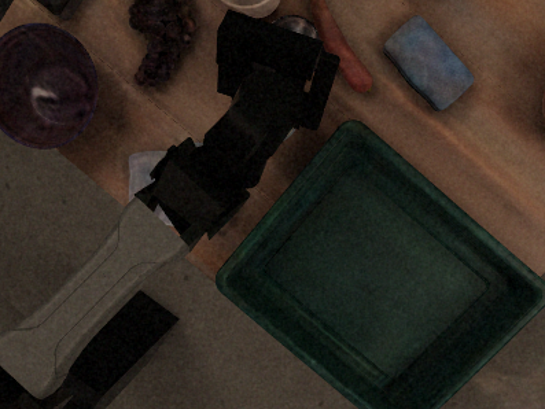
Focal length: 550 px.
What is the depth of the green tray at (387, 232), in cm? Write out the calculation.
Actual size ≈ 33.4 cm
Edge pixels: (280, 197), (481, 369)
Apparent size = sqrt((481 - 280)^2 + (369 - 197)^2) = 265 px
Distance from the camera = focal length * actual size / apparent size = 550 * 33.4 / 265 = 69.3 cm
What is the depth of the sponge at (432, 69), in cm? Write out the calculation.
Actual size ≈ 11.3 cm
Edge pixels: (397, 30), (458, 98)
Apparent size = sqrt((458 - 397)^2 + (98 - 30)^2) = 91 px
Distance from the camera = focal length * actual size / apparent size = 550 * 11.3 / 91 = 68.3 cm
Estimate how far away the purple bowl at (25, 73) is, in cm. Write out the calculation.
Actual size ≈ 15.9 cm
Edge pixels: (40, 23), (40, 149)
Apparent size = 149 - 23 = 126 px
Distance from the camera = focal length * actual size / apparent size = 550 * 15.9 / 126 = 69.4 cm
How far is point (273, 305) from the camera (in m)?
0.776
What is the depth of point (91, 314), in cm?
46.7
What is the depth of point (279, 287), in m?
0.780
